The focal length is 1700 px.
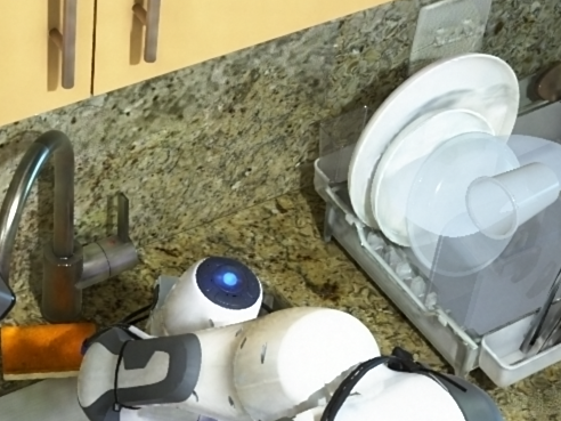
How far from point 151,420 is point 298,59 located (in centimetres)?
61.9

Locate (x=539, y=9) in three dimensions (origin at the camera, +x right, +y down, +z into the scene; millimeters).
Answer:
(352, -273, 2331)

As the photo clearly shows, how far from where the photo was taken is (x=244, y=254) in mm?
2200

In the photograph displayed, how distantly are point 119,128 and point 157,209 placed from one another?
0.18 meters

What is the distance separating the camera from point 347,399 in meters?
1.34

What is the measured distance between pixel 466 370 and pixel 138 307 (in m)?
0.41

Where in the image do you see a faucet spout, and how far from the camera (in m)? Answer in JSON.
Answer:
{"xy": [63, 186], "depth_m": 1.929}

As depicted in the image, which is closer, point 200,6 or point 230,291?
point 200,6

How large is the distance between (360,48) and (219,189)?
0.26 meters

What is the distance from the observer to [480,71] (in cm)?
211.2

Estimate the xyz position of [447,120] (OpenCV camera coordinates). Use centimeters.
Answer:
(20.5, -11.1, 210.9)

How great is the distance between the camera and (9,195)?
175.5 cm

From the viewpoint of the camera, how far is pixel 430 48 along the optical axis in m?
2.24

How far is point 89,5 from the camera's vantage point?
1429 millimetres

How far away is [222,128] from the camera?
2.12 m

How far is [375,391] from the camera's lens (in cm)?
134.9

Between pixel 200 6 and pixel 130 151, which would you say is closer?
pixel 200 6
